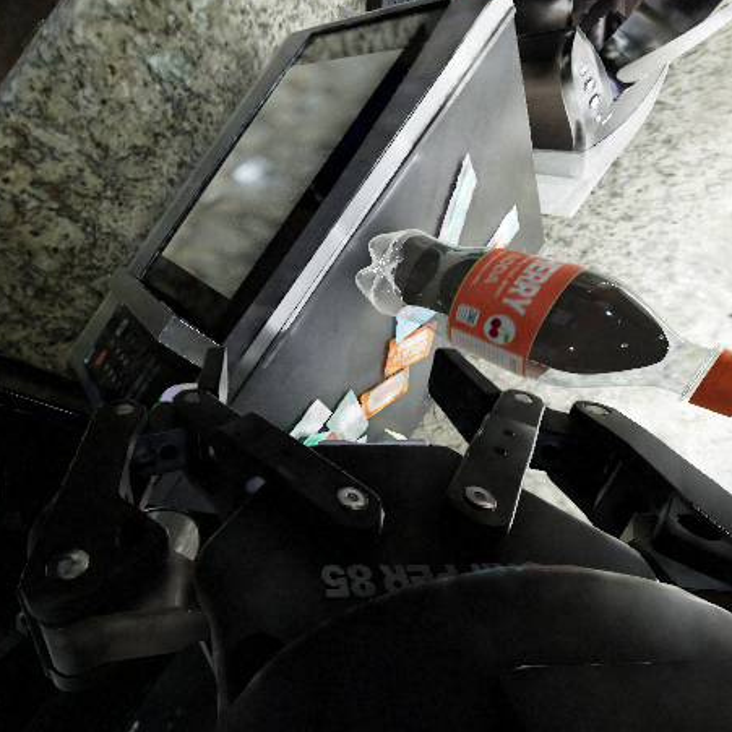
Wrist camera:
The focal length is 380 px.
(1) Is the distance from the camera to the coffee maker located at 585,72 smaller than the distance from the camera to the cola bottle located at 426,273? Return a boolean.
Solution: False
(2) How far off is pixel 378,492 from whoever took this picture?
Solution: Somewhere near 9 cm.
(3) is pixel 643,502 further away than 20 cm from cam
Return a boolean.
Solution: False
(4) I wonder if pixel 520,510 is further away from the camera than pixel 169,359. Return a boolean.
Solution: False
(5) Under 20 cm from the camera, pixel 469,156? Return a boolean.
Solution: False
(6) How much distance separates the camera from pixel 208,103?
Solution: 41 cm from the camera.
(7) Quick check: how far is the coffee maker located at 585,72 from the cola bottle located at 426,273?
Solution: Straight line: 35 cm.
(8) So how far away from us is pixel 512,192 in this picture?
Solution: The camera is 46 cm from pixel 512,192.
